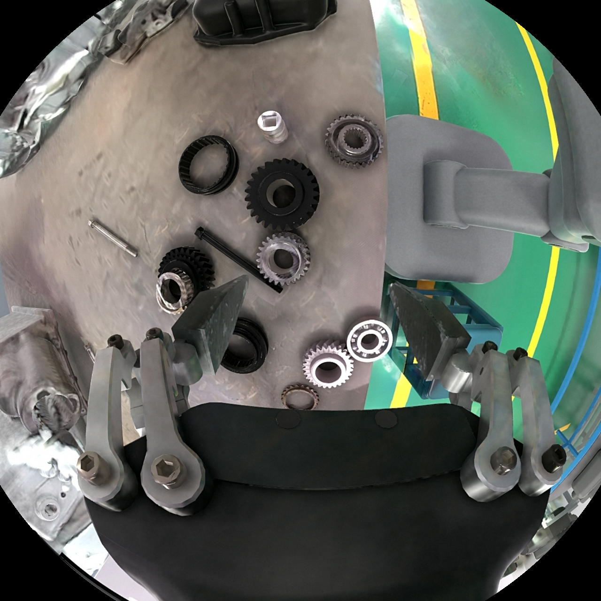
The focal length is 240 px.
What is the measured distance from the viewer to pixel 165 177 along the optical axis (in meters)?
0.232

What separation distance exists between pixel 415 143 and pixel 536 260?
3.289ft

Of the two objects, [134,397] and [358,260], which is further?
[358,260]

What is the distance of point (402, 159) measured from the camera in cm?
60.0

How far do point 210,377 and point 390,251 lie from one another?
2.015 ft

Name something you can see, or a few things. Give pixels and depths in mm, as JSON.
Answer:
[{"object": "large black helical gear", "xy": [268, 181], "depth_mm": 201}, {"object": "black grooved sleeve", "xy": [249, 327], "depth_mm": 256}, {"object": "steel ball bearing", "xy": [374, 323], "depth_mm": 249}, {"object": "silver helical gear", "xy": [294, 272], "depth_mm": 224}, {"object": "grey helical gear", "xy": [324, 352], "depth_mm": 260}, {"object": "dark synchro sleeve", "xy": [232, 153], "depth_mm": 206}]

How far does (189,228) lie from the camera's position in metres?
0.249

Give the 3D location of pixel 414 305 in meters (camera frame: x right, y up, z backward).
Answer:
(0.048, -0.002, -0.095)

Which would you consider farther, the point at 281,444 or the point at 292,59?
the point at 292,59

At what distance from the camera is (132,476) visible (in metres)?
0.025

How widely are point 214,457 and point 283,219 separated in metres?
0.206

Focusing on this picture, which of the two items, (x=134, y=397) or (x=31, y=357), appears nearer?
(x=134, y=397)

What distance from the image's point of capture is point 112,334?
12.08 inches

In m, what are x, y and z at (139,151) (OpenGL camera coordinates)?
(-0.207, 0.191, -0.222)

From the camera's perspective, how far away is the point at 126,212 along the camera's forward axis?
24.8cm

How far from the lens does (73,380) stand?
0.327 meters

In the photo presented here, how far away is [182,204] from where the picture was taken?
241 millimetres

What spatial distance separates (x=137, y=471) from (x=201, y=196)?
26.8 cm
